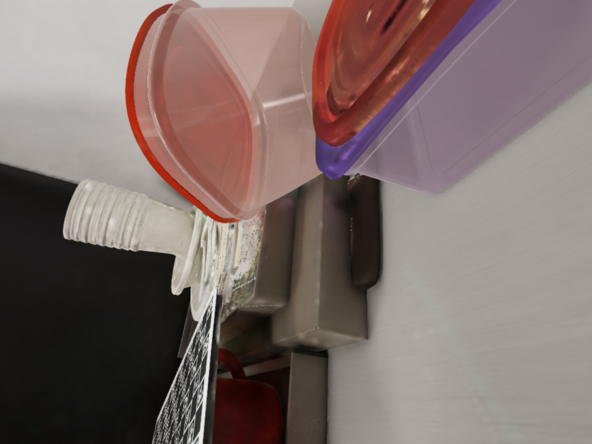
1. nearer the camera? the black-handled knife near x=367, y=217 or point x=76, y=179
the black-handled knife near x=367, y=217
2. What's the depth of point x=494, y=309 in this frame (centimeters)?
15.5 cm
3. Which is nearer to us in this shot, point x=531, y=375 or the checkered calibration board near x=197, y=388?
point x=531, y=375
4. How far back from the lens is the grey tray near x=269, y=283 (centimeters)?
28.1 cm
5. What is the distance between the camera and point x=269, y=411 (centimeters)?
31.4 cm
